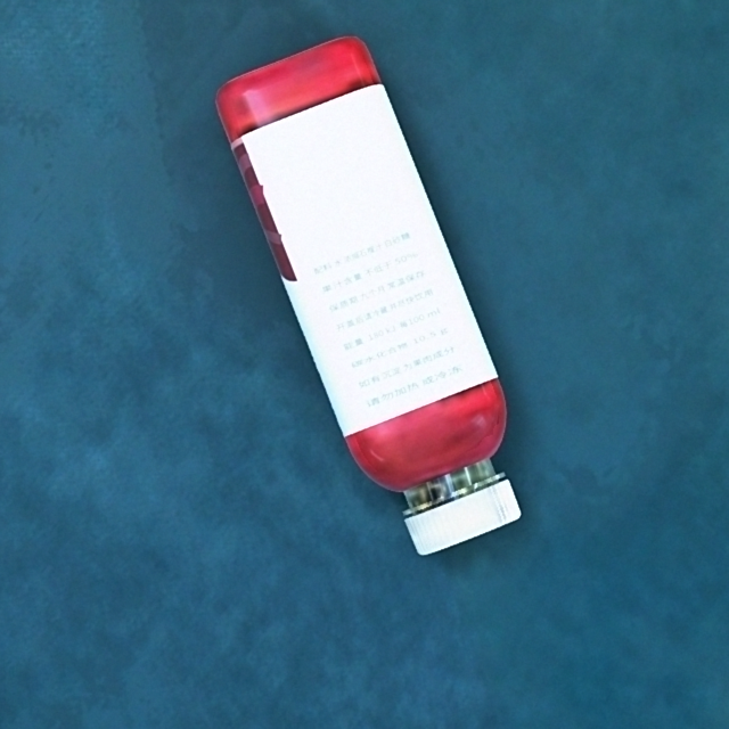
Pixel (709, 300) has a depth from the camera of 989 mm.
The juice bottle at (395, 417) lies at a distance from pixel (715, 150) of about 167 mm.
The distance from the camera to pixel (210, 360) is 989 mm.
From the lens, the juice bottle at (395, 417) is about 929 mm away.
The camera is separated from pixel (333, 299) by 931 mm.
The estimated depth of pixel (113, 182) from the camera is 993 mm.
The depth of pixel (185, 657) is 984 mm.
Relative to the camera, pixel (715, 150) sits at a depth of 992 mm.
